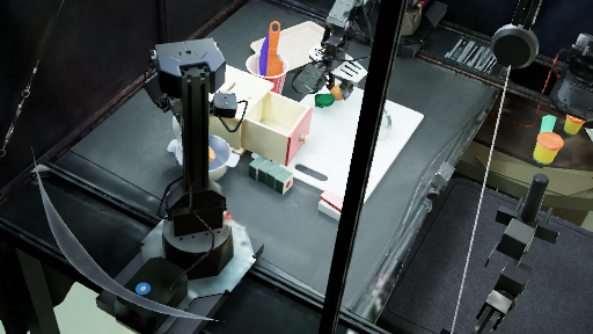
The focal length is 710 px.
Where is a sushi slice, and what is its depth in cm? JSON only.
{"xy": [283, 184], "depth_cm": 148.9}
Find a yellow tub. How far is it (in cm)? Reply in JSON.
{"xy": [553, 142], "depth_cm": 185.6}
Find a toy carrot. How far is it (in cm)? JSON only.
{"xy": [323, 100], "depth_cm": 168.4}
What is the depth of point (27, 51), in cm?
135.5
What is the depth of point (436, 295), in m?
1.527
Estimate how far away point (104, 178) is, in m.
1.507
